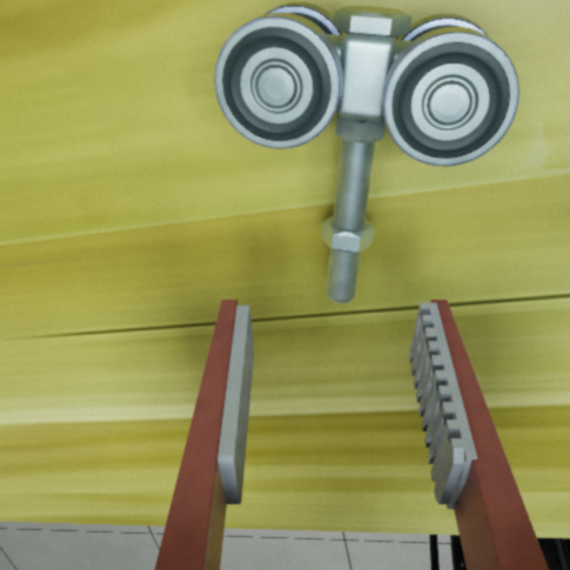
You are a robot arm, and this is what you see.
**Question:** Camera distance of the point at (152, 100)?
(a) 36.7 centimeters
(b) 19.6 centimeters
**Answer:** b

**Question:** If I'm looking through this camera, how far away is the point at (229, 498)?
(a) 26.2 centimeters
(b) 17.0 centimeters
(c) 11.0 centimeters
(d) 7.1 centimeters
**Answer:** c

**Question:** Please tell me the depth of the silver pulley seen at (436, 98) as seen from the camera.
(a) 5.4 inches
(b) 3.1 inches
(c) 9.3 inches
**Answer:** a

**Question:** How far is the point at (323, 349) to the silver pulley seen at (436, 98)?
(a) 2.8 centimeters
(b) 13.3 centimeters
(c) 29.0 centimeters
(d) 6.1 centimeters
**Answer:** b

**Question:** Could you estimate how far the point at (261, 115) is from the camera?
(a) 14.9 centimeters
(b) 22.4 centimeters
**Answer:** a

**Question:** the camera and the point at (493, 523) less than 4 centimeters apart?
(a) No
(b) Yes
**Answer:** a

